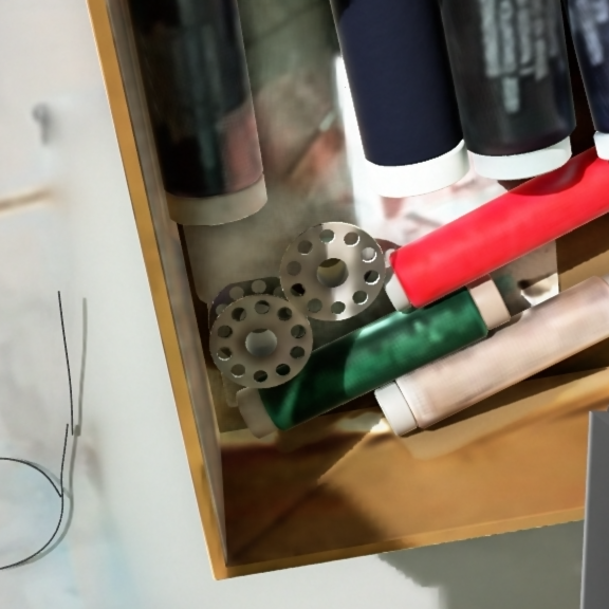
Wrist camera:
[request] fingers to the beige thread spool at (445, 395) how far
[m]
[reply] 0.103
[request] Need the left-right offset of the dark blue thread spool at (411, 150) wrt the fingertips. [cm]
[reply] right 3.5
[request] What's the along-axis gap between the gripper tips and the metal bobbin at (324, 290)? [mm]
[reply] 89
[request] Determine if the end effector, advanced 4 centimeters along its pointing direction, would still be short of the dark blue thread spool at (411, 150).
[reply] Yep.
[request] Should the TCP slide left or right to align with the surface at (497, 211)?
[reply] right
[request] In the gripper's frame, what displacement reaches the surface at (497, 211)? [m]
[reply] right 0.054, up 0.032, forward 0.088
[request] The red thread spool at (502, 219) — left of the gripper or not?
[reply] Nope.
